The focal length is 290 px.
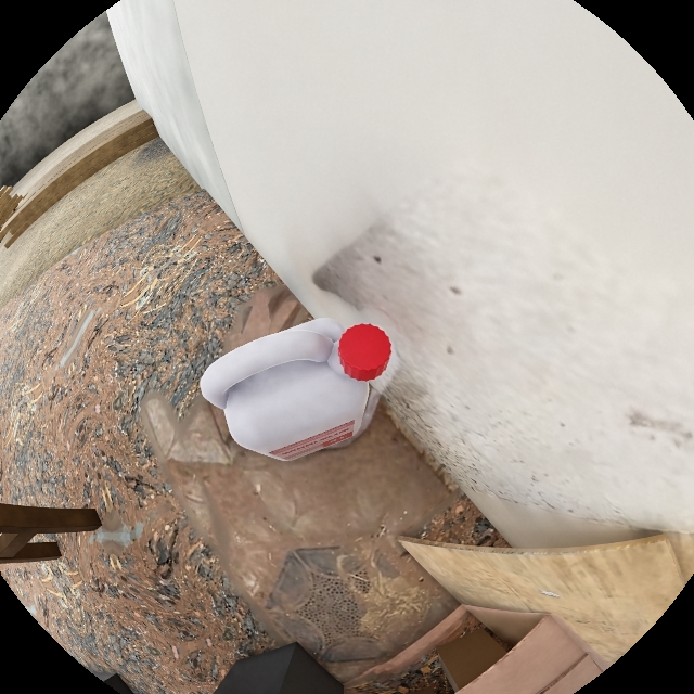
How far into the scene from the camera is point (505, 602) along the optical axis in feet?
0.728

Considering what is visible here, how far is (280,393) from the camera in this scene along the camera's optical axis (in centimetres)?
24.0

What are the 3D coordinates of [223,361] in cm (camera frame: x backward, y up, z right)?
(-21.1, -1.2, -9.7)

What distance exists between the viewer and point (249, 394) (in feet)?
0.785

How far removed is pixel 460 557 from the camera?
0.260 meters

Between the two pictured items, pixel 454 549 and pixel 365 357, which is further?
pixel 454 549

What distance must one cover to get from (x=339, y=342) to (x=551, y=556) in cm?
27.1

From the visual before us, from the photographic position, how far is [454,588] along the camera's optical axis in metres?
0.305

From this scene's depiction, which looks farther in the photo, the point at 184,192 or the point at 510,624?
the point at 184,192

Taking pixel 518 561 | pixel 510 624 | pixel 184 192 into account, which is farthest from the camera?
pixel 184 192

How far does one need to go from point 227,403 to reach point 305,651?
46.2 centimetres

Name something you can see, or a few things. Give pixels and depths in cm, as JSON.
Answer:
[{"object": "white jerrycan", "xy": [290, 385], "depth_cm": 24.3}]

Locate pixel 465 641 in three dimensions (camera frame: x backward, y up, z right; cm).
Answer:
(-26.5, -49.8, 20.1)

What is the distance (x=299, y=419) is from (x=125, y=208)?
1.215m

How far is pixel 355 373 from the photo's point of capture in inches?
9.05

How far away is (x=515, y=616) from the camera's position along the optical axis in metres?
0.216

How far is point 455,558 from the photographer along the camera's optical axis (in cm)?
26.8

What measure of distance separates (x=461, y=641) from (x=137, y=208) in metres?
1.551
